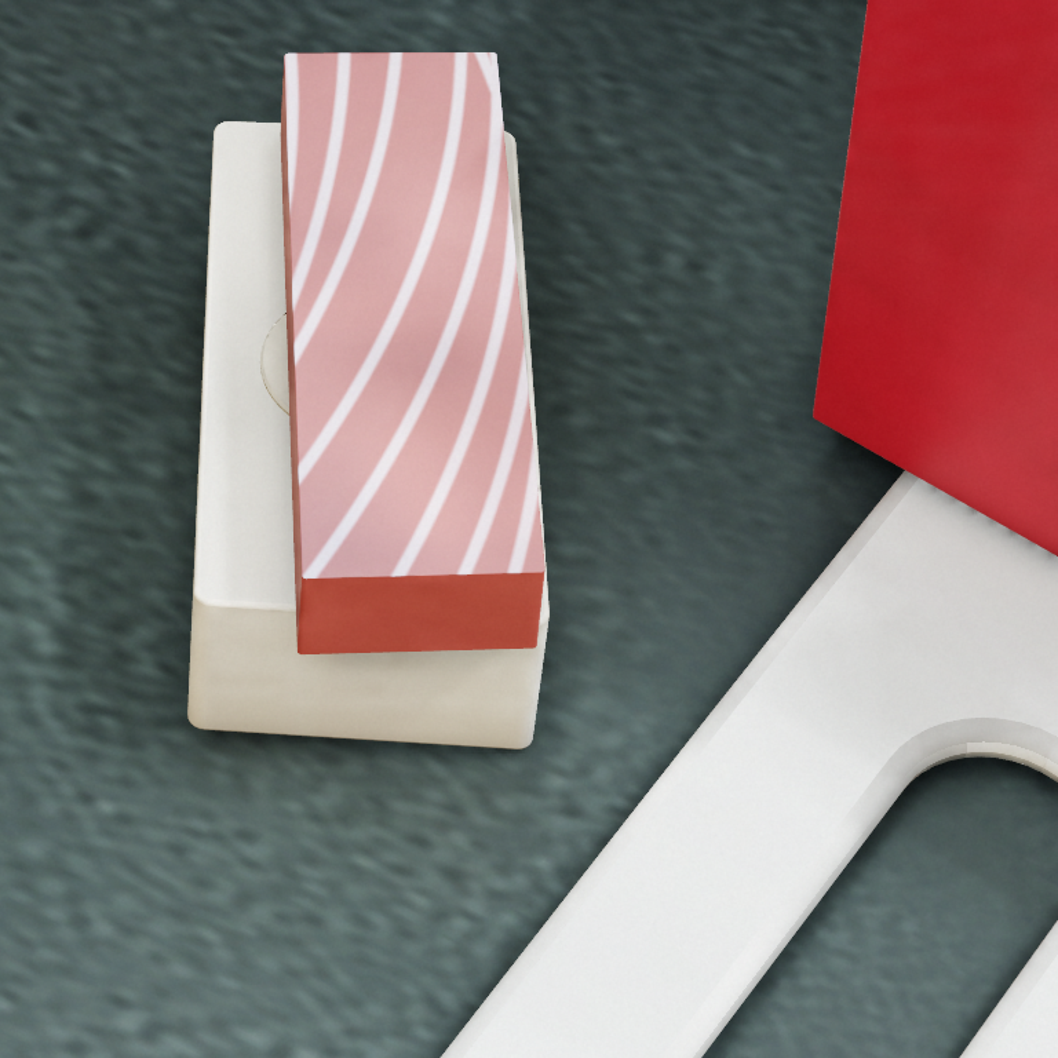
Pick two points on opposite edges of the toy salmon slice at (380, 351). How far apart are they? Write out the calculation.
Actual size ≈ 2.5 cm
Edge pixels: (288, 355), (524, 347)
Size in pixels = √((524 - 288)² + (355 - 347)²) = 236 px
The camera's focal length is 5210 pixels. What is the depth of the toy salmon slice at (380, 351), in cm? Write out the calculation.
Depth = focal length × actual size / size in pixels = 5210 × 2.5 / 236 = 55.2 cm
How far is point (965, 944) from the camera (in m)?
0.55
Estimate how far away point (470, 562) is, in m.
0.53
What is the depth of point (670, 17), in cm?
63.2
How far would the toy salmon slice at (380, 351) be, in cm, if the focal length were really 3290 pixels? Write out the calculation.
Depth = focal length × actual size / size in pixels = 3290 × 2.5 / 236 = 34.9 cm
